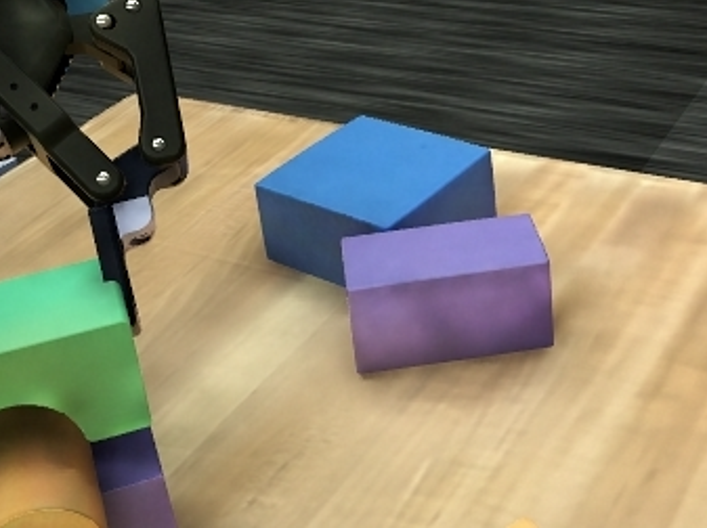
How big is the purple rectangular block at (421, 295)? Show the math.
Physical size ≈ 7.6 cm
Edge pixels: (348, 306), (551, 278)
Size in the image = √((551 − 348)² + (306 − 278)²) = 205 px
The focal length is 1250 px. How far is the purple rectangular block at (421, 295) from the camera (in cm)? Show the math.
Distance from the camera = focal length × physical size / size in the image = 1250 × 7.6 / 205 = 46.3 cm
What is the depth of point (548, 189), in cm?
58.5
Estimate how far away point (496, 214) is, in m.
0.56
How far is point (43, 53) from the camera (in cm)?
38.7
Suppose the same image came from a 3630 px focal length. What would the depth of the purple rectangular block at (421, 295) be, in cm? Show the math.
Distance from the camera = focal length × physical size / size in the image = 3630 × 7.6 / 205 = 134.6 cm
